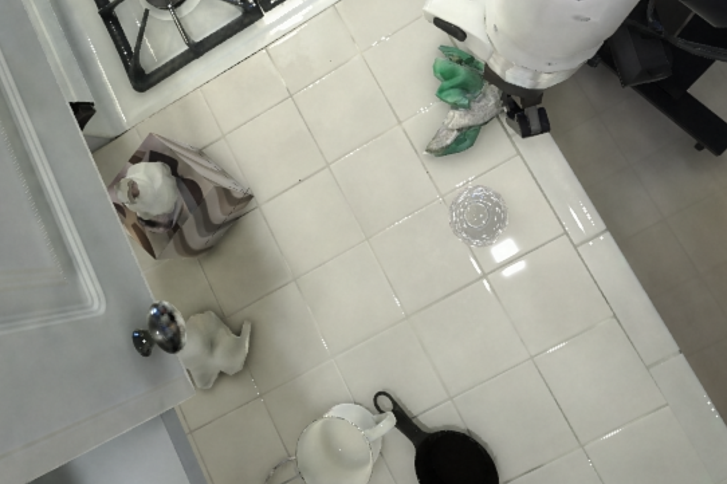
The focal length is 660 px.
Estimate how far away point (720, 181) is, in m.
1.608
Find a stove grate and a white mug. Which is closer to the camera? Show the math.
Stove grate: pixel (248, 3), depth ≈ 93.5 cm
White mug: pixel (342, 465), depth ≈ 81.3 cm
Depths: 81.3 < 93.5
Answer: white mug
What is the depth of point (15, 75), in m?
0.401
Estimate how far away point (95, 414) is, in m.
0.312
